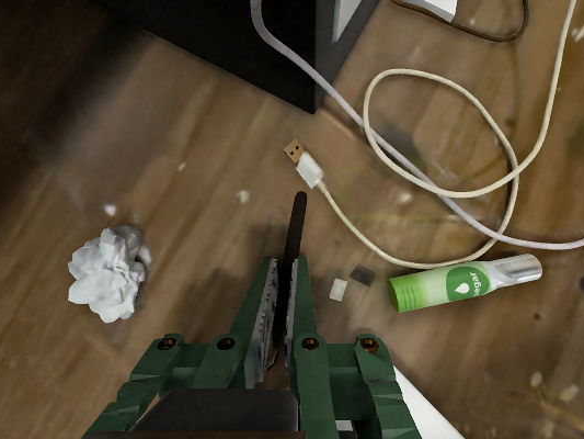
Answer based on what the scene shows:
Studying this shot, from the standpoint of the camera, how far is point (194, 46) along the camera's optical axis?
0.20 meters

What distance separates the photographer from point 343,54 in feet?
0.64

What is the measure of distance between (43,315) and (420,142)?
256mm

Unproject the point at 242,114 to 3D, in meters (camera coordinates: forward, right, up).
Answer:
(0.208, -0.032, 0.069)

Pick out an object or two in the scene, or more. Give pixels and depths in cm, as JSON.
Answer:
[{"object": "dark cord", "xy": [525, 2], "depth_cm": 20.5}, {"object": "pale lilac cord", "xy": [450, 204], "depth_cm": 17.4}, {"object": "green tube", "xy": [431, 289], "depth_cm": 16.4}, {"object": "crumpled white tissue", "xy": [109, 285], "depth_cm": 17.6}, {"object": "cream usb cable", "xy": [525, 164], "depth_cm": 16.3}]

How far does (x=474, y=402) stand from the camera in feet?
0.56

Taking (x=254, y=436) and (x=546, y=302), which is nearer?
(x=254, y=436)

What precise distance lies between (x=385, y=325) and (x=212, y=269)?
110 millimetres

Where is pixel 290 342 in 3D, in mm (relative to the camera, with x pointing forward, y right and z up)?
(116, 0, -46)

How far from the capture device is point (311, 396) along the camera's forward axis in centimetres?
8.5

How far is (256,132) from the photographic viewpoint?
20.5 centimetres

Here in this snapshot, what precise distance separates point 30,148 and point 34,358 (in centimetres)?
13.1

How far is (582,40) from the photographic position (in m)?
0.20

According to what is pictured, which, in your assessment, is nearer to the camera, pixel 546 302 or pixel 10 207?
pixel 546 302

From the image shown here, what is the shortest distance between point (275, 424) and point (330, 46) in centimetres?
17.0

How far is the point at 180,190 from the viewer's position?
0.664ft

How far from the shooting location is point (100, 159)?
20.9 centimetres

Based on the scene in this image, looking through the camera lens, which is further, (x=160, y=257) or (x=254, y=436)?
(x=160, y=257)
